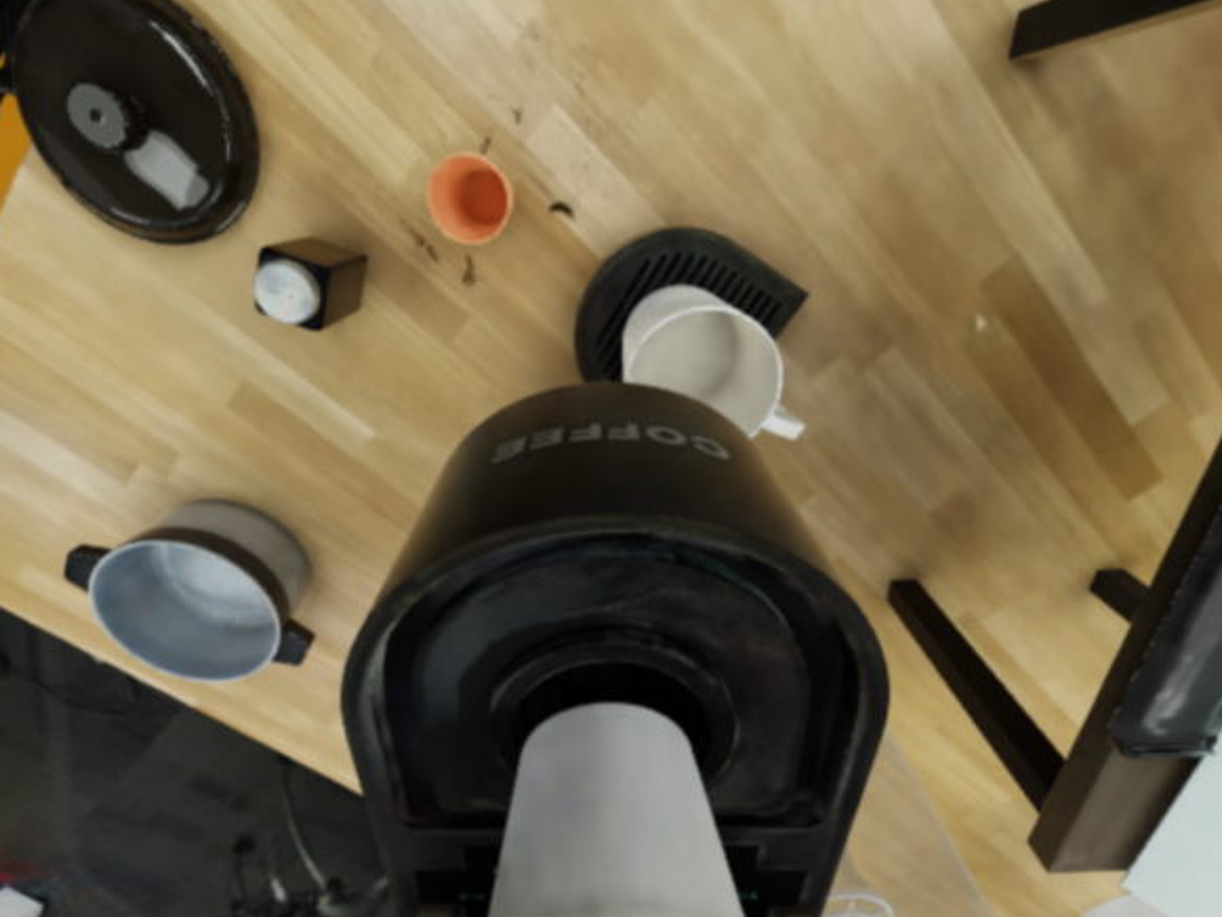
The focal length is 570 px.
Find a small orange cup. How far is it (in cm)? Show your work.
Position in the image: (461, 215)
Edges: (435, 165), (500, 229)
Size in the image = √((500 - 435)² + (229 - 165)²) = 91 px
Physical size ≈ 4.8 cm
Depth = focal length · physical size / size in the image = 570 · 4.8 / 91 = 30.1 cm
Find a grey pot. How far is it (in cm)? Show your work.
Position in the image: (213, 619)
Edges: (172, 507), (213, 683)
Size in the image = √((213 - 172)² + (683 - 507)²) = 181 px
Physical size ≈ 13.2 cm
Depth = focal length · physical size / size in the image = 570 · 13.2 / 181 = 41.6 cm
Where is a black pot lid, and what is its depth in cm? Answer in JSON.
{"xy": [78, 74], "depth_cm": 28.3}
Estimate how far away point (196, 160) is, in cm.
30.1
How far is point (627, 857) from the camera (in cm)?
8.2
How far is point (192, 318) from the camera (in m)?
0.356
